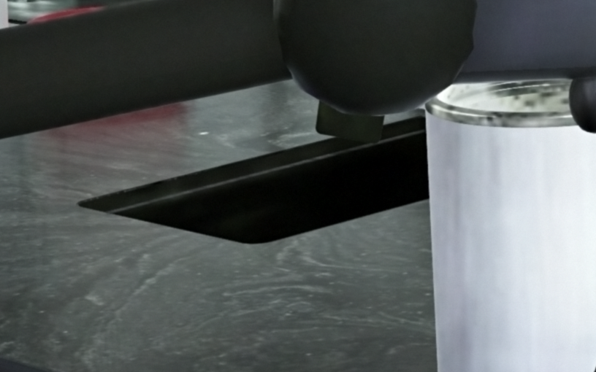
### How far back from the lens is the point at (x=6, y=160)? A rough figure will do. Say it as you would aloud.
sixty-six inches

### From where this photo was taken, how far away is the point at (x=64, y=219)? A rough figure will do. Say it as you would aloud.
sixty-one inches

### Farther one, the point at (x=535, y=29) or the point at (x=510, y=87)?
the point at (x=510, y=87)

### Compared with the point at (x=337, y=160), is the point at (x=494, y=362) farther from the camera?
no

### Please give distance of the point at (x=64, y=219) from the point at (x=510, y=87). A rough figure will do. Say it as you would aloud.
seventeen inches

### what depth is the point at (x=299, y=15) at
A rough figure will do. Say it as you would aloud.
twenty-two inches

